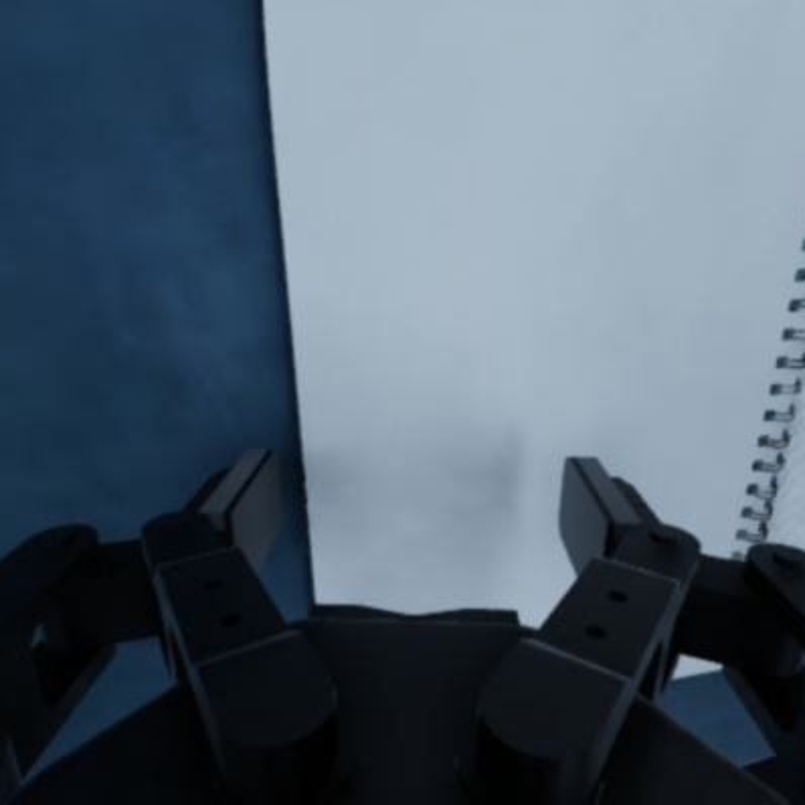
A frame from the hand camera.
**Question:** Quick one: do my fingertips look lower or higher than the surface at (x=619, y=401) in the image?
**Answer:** Lower

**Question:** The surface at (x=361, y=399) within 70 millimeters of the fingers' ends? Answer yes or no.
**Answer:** Yes

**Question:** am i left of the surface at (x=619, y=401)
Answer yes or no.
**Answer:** Yes

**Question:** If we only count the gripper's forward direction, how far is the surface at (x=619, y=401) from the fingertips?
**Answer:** 26 millimeters

